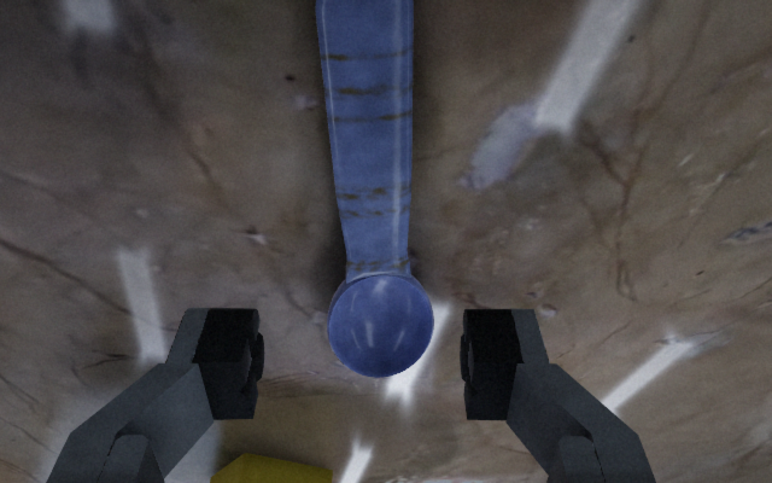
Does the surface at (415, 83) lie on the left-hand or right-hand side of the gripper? Right
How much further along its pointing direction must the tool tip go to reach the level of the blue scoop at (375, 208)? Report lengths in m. ~0.032 meters
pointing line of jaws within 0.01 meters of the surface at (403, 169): No
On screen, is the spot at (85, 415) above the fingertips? No
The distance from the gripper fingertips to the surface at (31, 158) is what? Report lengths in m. ~0.095 meters
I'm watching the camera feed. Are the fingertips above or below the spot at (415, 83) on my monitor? Below
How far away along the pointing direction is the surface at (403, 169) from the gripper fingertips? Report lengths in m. ~0.031 meters
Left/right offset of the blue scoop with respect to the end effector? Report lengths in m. 0.003 meters right
